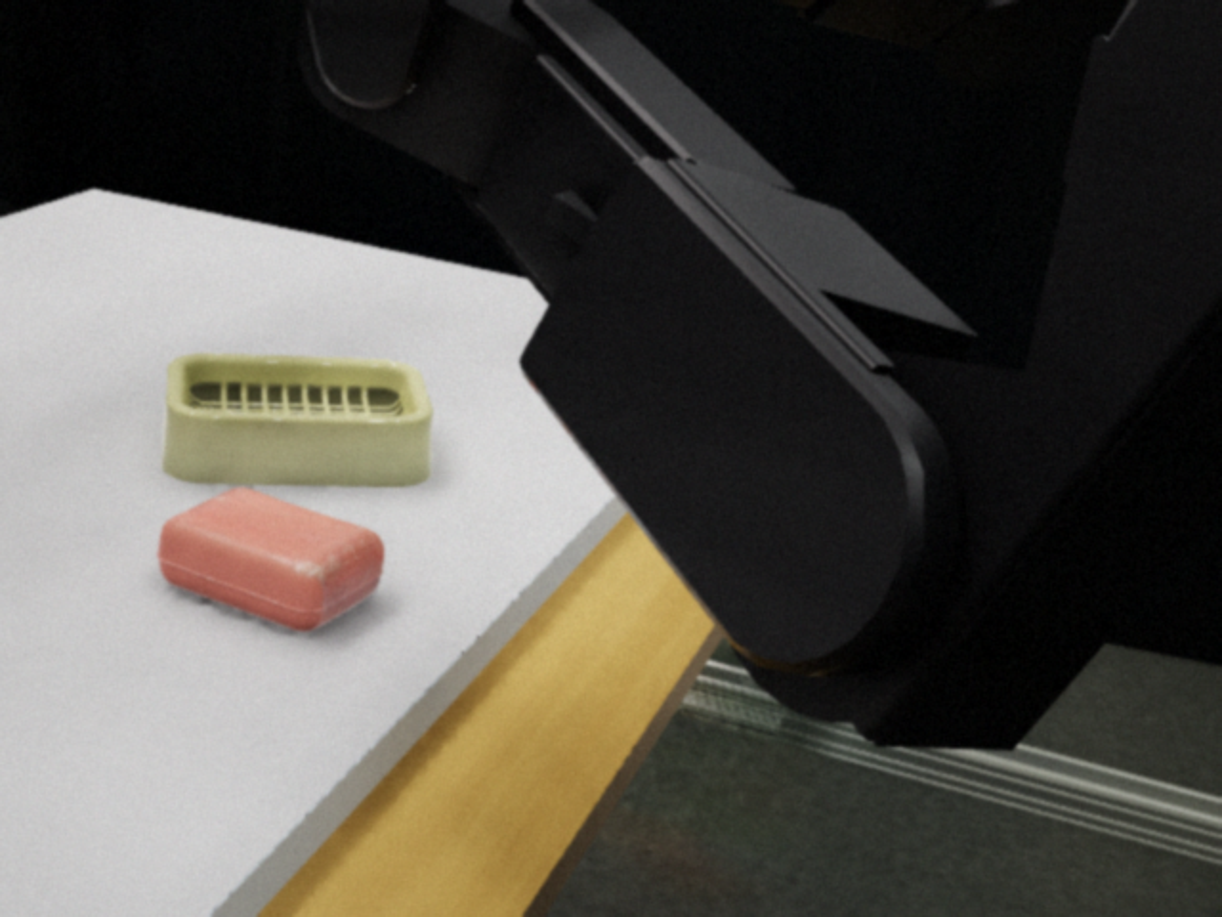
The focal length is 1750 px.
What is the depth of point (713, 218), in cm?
49.6
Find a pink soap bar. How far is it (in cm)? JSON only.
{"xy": [237, 551], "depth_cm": 67.5}
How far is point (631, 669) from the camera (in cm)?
71.9
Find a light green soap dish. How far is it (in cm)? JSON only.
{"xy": [319, 432], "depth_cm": 79.9}
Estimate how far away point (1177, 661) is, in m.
2.210
